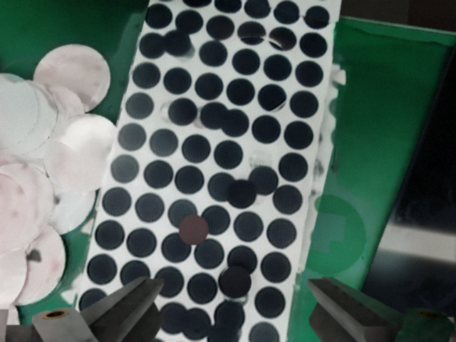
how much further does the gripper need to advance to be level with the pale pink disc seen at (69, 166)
Approx. 1.5 cm.
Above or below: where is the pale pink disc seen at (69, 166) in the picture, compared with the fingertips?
Above.
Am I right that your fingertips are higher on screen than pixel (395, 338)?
Yes.
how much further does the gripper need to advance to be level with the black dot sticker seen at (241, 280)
Approx. 1.3 cm.
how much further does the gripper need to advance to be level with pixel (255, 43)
Approx. 0.9 cm.
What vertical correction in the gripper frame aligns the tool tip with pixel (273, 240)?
Up 2.6 cm.
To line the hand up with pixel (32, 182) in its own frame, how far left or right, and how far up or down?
Left 12.0 cm / up 6.1 cm.
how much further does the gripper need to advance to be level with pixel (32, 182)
Approx. 1.2 cm.
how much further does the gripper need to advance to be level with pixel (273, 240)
Approx. 1.4 cm.
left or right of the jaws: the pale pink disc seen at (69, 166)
Left.
